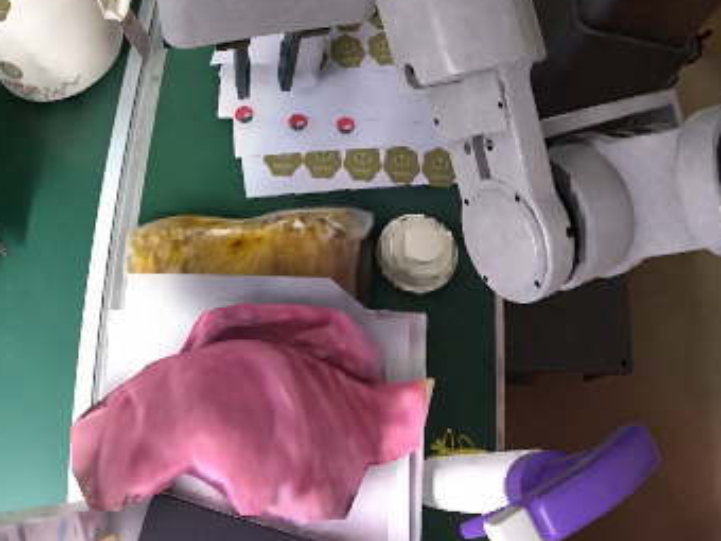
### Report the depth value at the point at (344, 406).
Around 42.7 cm

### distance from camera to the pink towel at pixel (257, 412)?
Around 36.6 cm

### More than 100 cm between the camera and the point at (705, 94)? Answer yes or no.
Yes

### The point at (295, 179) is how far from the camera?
Around 61.7 cm

